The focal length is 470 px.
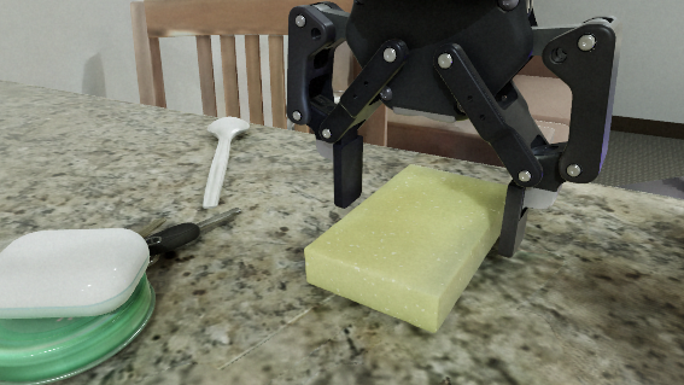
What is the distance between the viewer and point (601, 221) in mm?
275

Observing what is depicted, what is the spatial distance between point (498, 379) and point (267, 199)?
0.18 m

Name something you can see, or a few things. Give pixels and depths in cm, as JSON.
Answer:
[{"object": "yellow sponge", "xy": [418, 283], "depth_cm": 19.6}, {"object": "wooden chair", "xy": [222, 22], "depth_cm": 86.5}, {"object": "keys", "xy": [171, 237], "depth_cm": 25.6}, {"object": "white plastic spoon", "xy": [234, 126], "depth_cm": 41.1}, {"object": "white rounded case", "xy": [25, 286], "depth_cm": 17.8}]

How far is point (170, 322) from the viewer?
209mm

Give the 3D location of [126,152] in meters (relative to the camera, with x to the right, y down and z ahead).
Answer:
(-0.176, -0.032, 0.389)

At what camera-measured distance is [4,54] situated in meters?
0.77

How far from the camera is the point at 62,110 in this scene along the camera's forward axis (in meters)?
0.50

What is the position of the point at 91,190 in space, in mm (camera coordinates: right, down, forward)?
(-173, -2, 329)

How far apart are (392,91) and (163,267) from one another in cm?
14.6

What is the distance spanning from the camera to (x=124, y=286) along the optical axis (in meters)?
0.19

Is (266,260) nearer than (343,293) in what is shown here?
No

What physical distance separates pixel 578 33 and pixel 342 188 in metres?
0.13

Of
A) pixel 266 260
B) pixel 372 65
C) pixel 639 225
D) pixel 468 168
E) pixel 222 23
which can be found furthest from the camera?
pixel 222 23

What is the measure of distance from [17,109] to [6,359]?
1.406 ft

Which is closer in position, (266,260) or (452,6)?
(452,6)

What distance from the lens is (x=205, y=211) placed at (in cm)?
29.7

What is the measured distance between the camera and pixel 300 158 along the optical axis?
369 mm

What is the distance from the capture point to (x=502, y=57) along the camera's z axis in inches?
7.24
